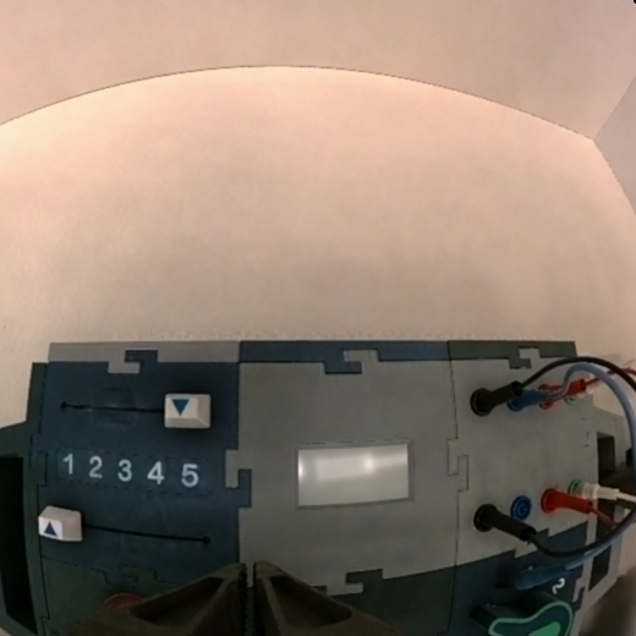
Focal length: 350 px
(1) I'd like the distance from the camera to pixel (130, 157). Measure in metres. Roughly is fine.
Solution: 0.28 m
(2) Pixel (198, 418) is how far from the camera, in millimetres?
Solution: 122 mm
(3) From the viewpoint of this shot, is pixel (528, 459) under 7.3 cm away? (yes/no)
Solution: no
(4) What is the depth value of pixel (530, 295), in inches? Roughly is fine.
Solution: 11 in
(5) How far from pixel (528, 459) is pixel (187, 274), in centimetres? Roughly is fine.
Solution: 25 cm
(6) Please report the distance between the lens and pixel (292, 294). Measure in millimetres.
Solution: 250 mm
